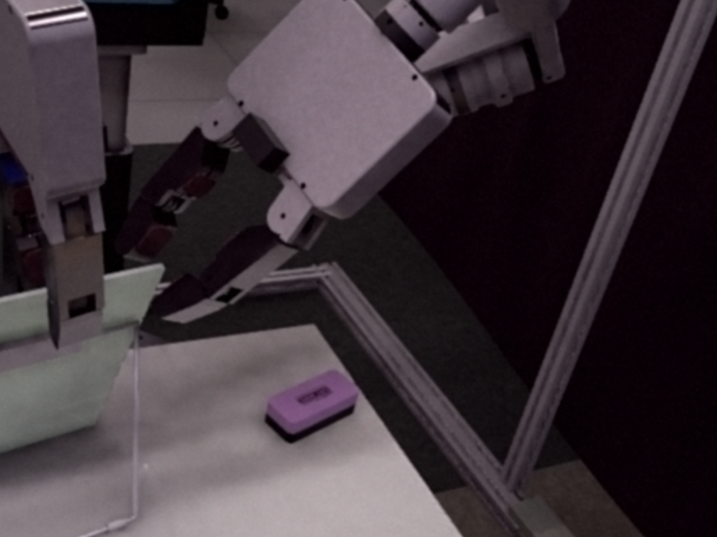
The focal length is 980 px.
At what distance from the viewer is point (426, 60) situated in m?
1.006

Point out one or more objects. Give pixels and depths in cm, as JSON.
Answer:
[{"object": "whiteboard eraser", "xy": [339, 401], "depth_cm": 110.9}]

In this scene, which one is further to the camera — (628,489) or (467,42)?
(628,489)

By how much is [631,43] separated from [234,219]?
1.195m

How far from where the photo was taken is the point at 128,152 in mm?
1248

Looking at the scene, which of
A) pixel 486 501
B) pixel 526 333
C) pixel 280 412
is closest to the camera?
pixel 280 412

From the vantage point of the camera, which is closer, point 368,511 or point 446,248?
point 368,511

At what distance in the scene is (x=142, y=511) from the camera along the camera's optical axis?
37.89 inches

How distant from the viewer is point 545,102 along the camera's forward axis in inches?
85.30

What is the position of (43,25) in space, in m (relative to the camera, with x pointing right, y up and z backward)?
(-0.177, 0.137, -0.548)

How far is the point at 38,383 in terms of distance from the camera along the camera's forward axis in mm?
897

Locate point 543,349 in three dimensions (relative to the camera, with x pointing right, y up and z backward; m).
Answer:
(0.419, -0.184, -2.230)

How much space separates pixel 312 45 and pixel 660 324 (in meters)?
1.271

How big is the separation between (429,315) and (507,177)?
0.406 m

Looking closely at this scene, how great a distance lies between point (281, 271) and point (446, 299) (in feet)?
1.441

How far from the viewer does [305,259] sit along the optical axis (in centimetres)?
257.8

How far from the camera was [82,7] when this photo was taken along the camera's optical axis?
561 mm

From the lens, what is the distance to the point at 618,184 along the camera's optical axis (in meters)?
1.600
